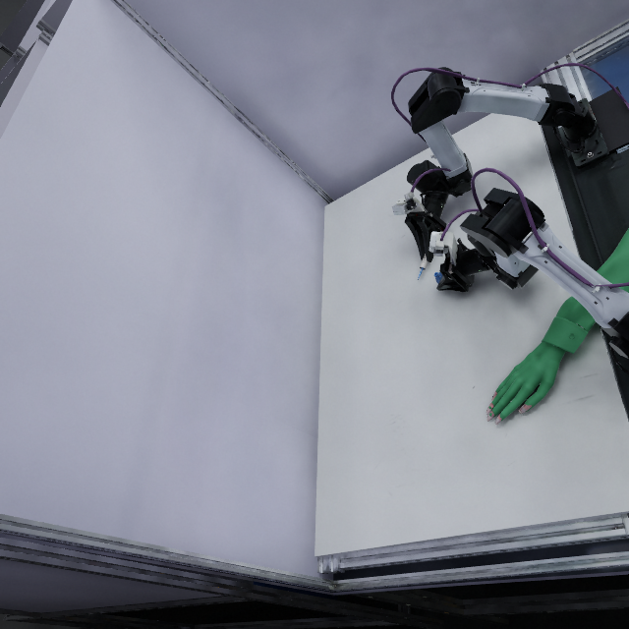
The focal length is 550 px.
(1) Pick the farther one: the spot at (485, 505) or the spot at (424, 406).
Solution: spot at (424, 406)
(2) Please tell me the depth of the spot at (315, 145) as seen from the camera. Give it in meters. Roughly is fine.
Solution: 1.7
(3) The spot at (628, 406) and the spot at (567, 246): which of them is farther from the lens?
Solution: spot at (567, 246)
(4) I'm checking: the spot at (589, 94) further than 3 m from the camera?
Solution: no
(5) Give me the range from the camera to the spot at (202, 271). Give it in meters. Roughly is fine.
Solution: 1.3
